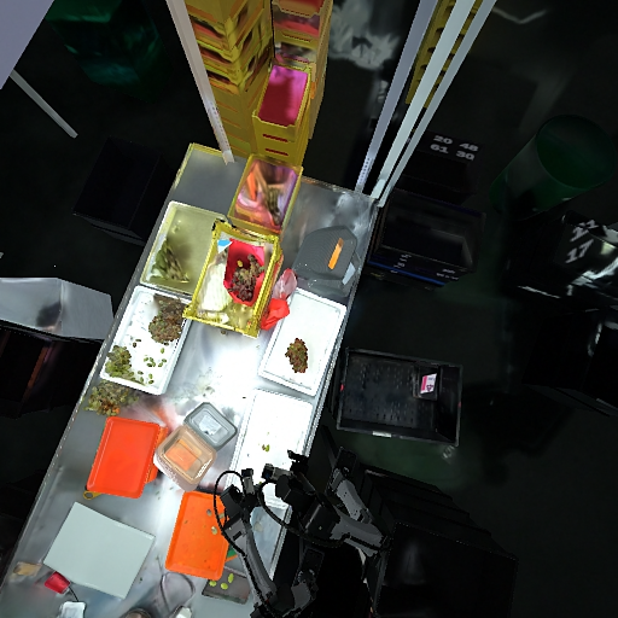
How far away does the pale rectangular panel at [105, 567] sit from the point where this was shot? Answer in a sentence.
Seen from the camera, the pale rectangular panel at [105, 567] lies at a depth of 1.23 m.
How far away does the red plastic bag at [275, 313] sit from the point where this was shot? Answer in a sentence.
Seen from the camera, the red plastic bag at [275, 313] lies at a depth of 1.32 m.
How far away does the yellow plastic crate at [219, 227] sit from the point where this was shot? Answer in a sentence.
Seen from the camera, the yellow plastic crate at [219, 227] lies at a depth of 1.29 m.
